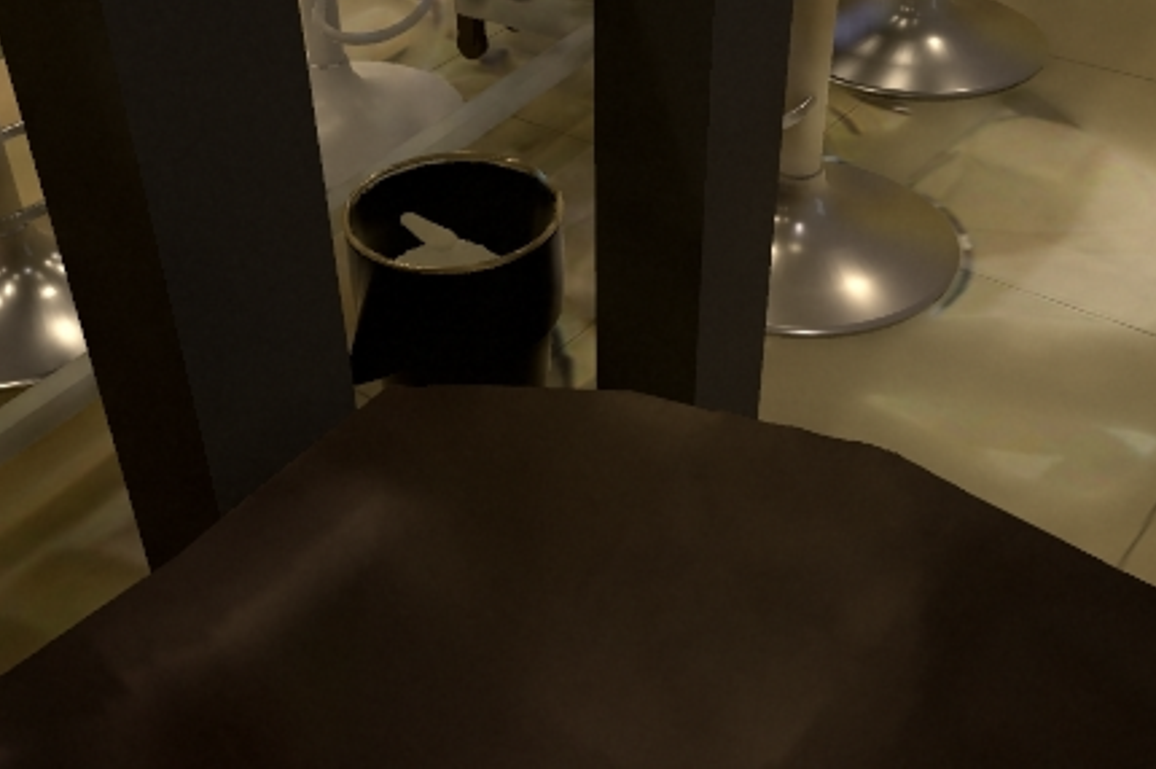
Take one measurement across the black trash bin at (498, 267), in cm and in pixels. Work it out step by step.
True span ≈ 21.2 cm
Edge pixels: (346, 271), (563, 267)
Span in the image = √((563 − 346)² + (271 − 267)²) = 217 px
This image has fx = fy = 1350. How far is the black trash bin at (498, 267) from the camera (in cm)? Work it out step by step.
Distance from the camera = focal length × true span / span in the image = 1350 × 21.2 / 217 = 131.9 cm
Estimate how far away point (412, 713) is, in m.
0.672
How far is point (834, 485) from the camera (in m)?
0.713
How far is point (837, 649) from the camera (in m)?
0.658
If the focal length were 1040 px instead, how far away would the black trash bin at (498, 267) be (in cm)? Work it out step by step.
Distance from the camera = focal length × true span / span in the image = 1040 × 21.2 / 217 = 101.6 cm
